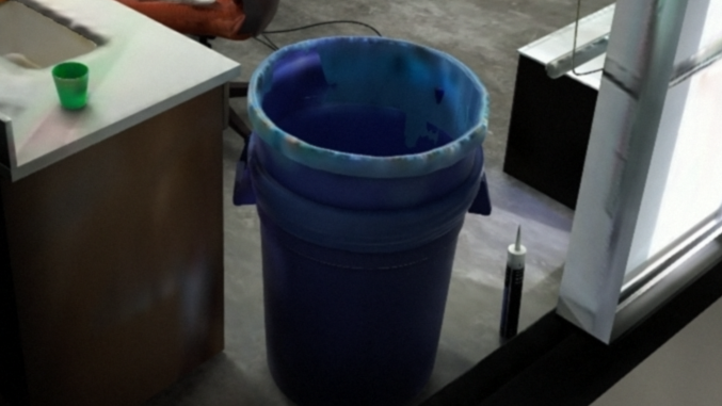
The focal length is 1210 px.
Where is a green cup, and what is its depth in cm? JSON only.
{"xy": [71, 92], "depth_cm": 253.1}
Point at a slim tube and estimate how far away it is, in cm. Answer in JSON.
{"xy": [511, 305], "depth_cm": 324.9}
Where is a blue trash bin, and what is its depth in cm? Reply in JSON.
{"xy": [335, 115], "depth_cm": 306.5}
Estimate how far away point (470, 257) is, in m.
3.666
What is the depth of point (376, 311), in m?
2.844
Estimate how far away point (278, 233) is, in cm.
279.9
